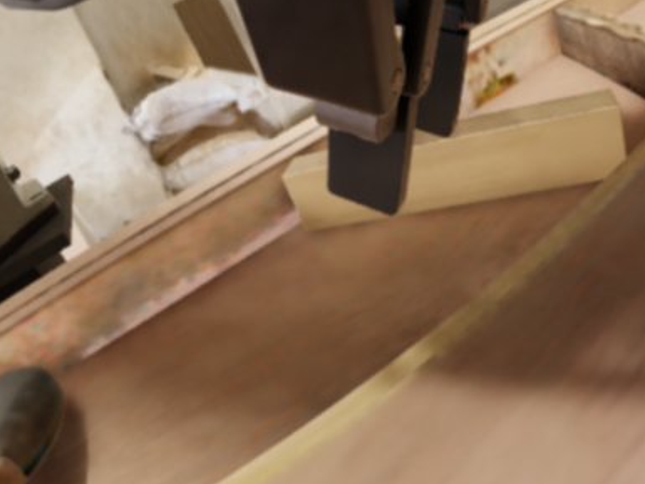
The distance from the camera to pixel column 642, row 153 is 162 millimetres.
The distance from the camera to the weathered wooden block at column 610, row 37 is 279 millimetres.
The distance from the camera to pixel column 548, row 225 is 212 millimetres.
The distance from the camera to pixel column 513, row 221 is 224 millimetres.
